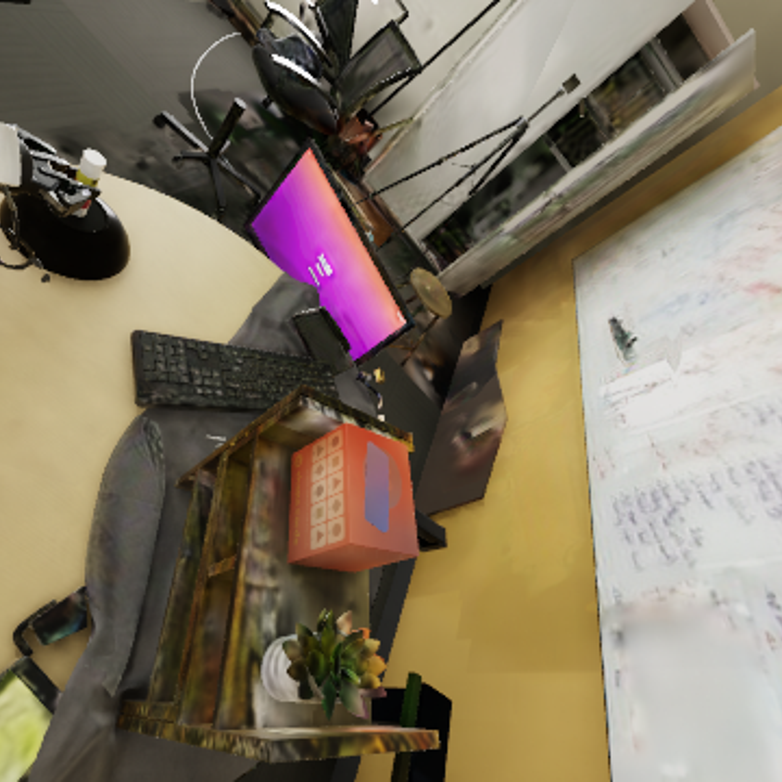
[request] Edge to edge, how wide is the red box near (346,494)? No need to be exact.
[reply] It measures about 14 centimeters.
[request] Give the depth of the office chair near (279,61) relative to the camera. No need to be exact.
[reply] About 199 centimeters.
[request] Based on this photo, what's the distance between the red box near (346,494) and the black keyboard near (218,381)? No need to be exact.
[reply] I get 46 centimeters.
